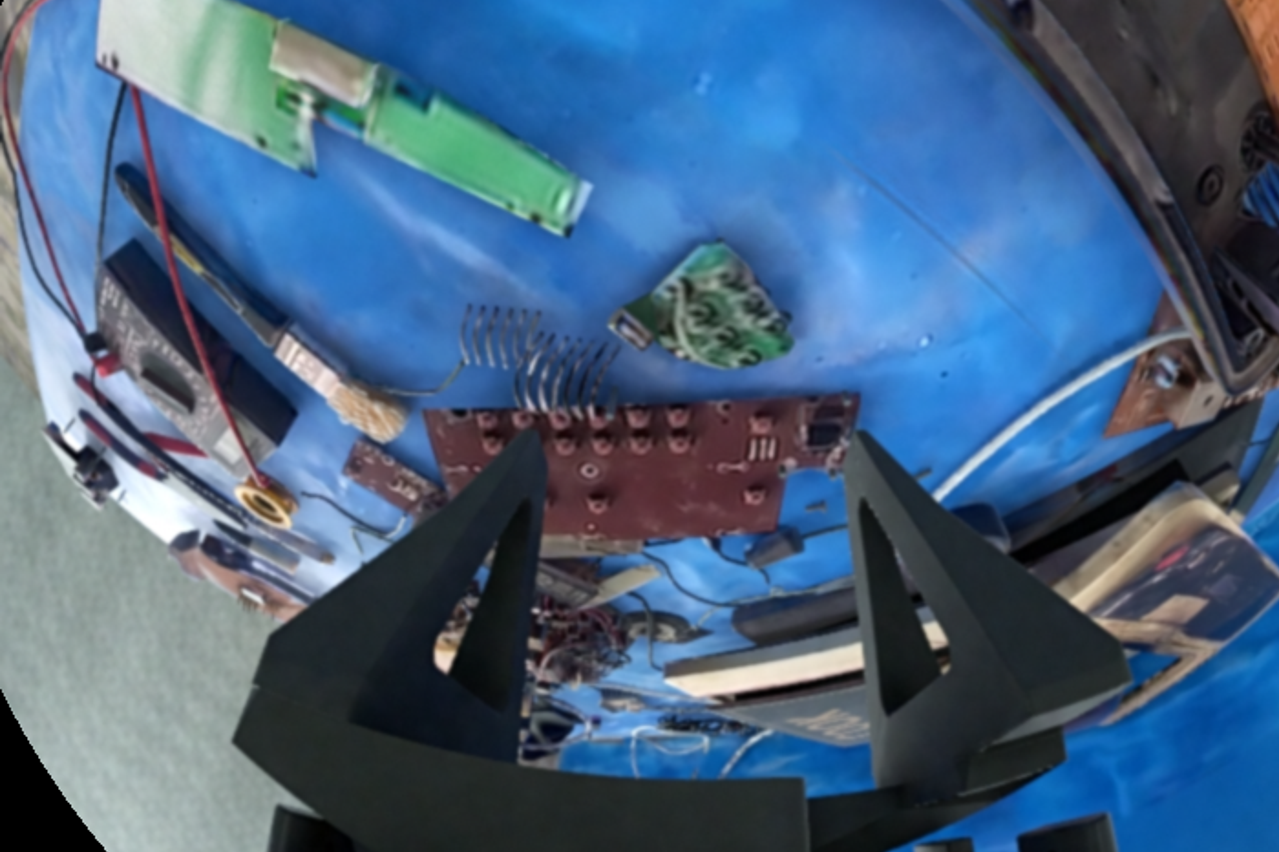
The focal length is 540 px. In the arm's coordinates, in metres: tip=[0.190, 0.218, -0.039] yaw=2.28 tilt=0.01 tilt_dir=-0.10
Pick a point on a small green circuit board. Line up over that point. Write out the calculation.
Small green circuit board: pixel (689, 317)
Spot straight below the gripper: (697, 318)
Gap right in the picture ~ -0.002 m
Gap up in the picture ~ 0.001 m
Picture right, in the arm's axes = (cos(yaw), sin(yaw)) = (cos(2.28), sin(2.28)) = (-0.651, 0.759)
Picture up, in the arm's axes = (-sin(yaw), cos(yaw)) = (-0.759, -0.651)
Move = gap right * picture right + gap up * picture up = -0.002 * (-0.651, 0.759) + 0.001 * (-0.759, -0.651) = (0.001, -0.002) m
Target = tip + move = (0.190, 0.218) + (0.001, -0.002) = (0.191, 0.216) m
Distance to move = sqrt(0.001**2 + (-0.002)**2) = 0.002 m
Lined up before the move (within 0.02 m)? 0.002 < 0.02, so yes
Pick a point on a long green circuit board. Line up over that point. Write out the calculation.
Long green circuit board: pixel (187, 68)
Spot straight below the gripper: (697, 318)
Gap right in the picture ~ -0.145 m
Gap up in the picture ~ 0.101 m
Picture right, in the arm's axes = (cos(yaw), sin(yaw)) = (cos(2.28), sin(2.28)) = (-0.651, 0.759)
Picture up, in the arm's axes = (-sin(yaw), cos(yaw)) = (-0.759, -0.651)
Move = gap right * picture right + gap up * picture up = -0.145 * (-0.651, 0.759) + 0.101 * (-0.759, -0.651) = (0.018, -0.176) m
Target = tip + move = (0.190, 0.218) + (0.018, -0.176) = (0.208, 0.042) m
Distance to move = sqrt(0.018**2 + (-0.176)**2) = 0.177 m
Lined up before the move (within 0.02 m)? 0.177 >= 0.02, so no
